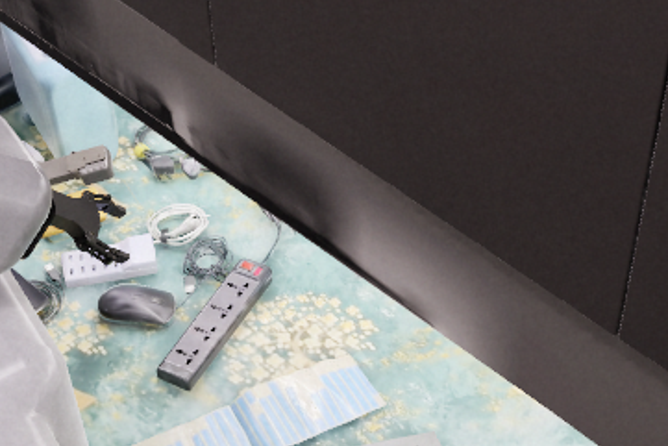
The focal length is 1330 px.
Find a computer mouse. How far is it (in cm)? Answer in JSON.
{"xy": [119, 308], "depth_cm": 188.5}
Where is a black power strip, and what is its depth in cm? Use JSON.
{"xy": [206, 343], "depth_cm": 184.1}
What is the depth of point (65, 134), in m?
2.016
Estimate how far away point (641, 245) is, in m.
0.906
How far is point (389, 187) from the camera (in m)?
1.105
